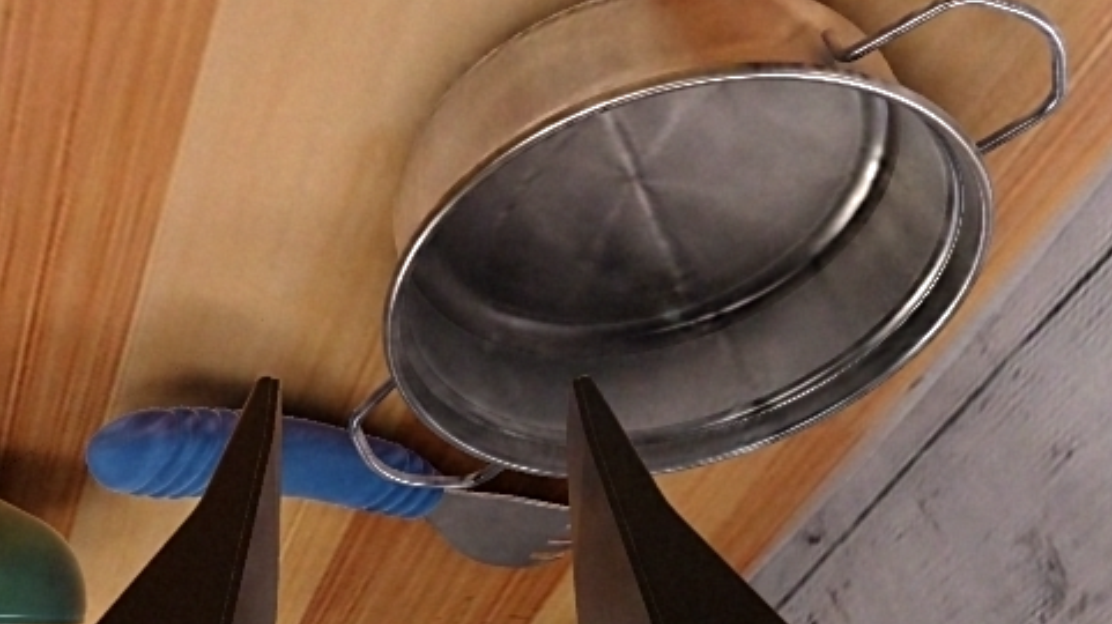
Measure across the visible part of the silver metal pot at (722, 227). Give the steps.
Real span ≈ 9.9 cm
Edge pixels: (393, 234), (994, 234)
Span in the image = 994 − 393 = 601 px
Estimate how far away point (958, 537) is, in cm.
29.5
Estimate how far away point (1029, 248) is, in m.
0.278
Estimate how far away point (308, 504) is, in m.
0.309
